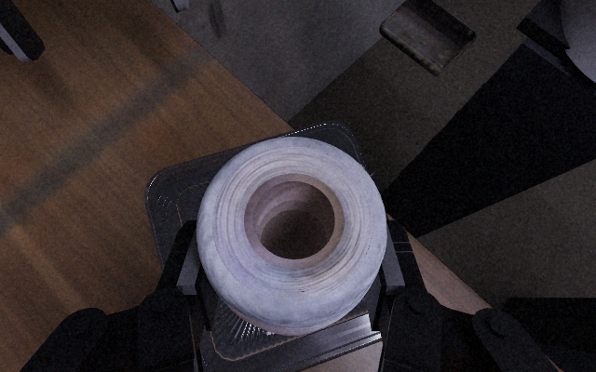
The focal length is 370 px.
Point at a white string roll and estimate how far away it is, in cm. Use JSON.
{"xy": [266, 207], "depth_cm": 10.2}
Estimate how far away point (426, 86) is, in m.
1.339
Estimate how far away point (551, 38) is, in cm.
34.8
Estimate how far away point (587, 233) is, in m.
1.201
